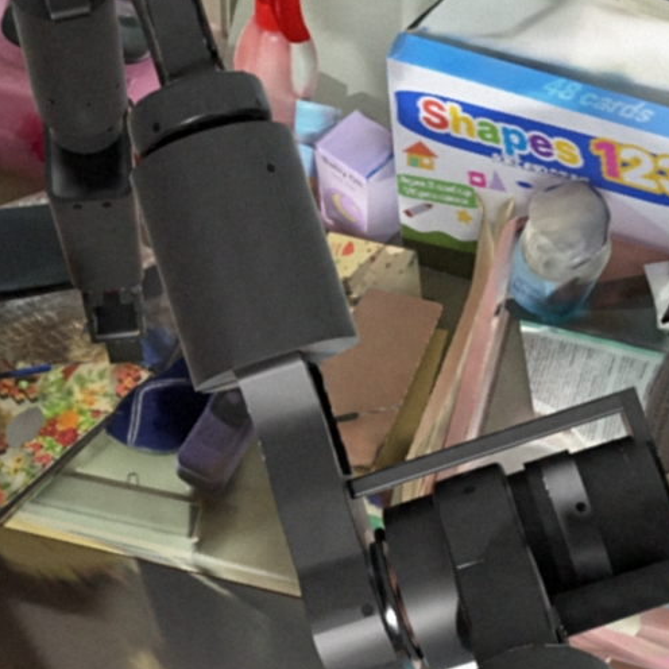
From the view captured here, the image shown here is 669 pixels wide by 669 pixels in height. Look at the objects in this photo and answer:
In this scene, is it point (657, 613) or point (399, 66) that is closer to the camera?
point (657, 613)

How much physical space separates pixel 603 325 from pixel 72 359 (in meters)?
0.371

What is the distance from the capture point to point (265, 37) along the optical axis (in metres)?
0.890

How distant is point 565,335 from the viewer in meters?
0.825

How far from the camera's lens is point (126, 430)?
0.909 metres

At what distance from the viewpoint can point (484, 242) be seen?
870 mm

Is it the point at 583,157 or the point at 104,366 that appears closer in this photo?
the point at 583,157

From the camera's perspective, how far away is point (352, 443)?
0.874 m

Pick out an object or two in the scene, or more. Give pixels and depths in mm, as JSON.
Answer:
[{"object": "light blue bottle", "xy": [538, 293], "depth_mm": 834}]

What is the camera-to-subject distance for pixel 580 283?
0.824m

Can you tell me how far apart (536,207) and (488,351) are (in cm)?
9.6

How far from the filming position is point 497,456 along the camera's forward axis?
0.781 m

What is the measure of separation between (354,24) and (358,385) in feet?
0.867

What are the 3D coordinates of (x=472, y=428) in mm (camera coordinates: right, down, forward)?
(87, 59, 820)

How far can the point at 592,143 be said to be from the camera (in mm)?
806

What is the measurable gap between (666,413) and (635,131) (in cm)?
16.9

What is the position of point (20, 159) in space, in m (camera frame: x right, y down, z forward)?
(-0.238, -0.133, 1.015)
